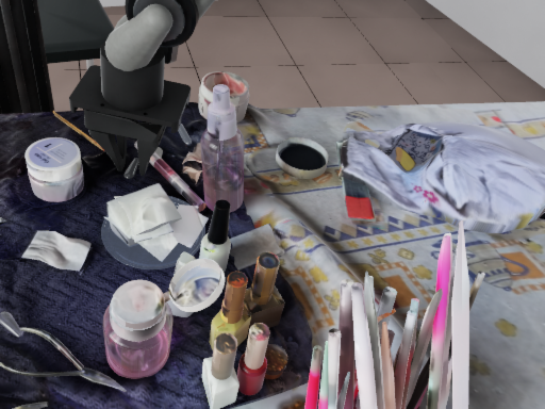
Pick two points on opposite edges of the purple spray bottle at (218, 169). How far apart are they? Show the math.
True span ≈ 4.1 cm
Edge pixels: (202, 169), (243, 169)
Apparent span = 243 − 202 = 41 px
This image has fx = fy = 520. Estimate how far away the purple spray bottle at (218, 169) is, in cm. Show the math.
Depth = focal length × true span / apparent span = 520 × 4.1 / 41 = 52.0 cm
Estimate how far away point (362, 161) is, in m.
0.636
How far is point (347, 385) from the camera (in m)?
0.313
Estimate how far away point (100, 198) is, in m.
0.550
